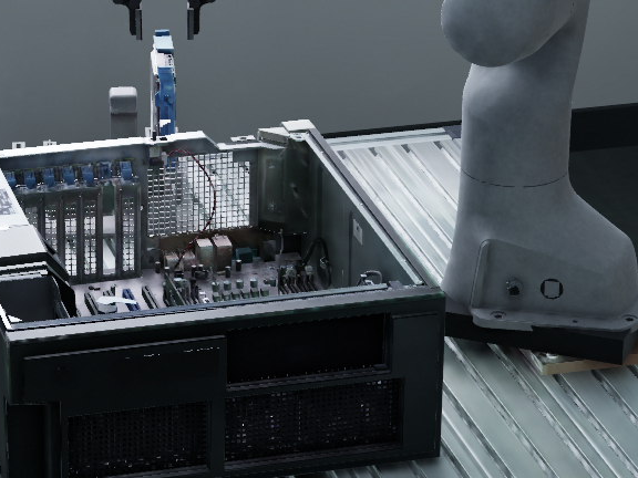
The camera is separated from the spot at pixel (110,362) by 2.9 meters.
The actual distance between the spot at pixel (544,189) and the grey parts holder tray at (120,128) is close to 0.5 meters.
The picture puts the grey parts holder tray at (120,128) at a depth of 3.6 meters.
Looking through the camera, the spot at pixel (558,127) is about 3.3 meters away.
